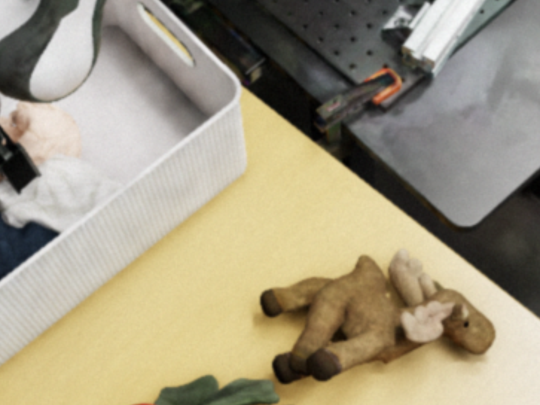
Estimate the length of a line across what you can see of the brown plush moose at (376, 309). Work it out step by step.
Real size: about 10.9 cm
Edge pixels: (367, 254), (385, 364)
Size in the image = sqrt((385 - 367)^2 + (364 - 254)^2) = 111 px
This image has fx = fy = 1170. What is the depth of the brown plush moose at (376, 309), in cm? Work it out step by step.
Distance from the camera = focal length * real size / size in the image = 1170 * 10.9 / 111 = 114.9 cm
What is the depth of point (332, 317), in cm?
113.0
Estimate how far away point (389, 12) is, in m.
1.336
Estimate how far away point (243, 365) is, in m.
1.178
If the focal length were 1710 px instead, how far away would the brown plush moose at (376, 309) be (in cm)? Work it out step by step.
Distance from the camera = focal length * real size / size in the image = 1710 * 10.9 / 111 = 167.9 cm
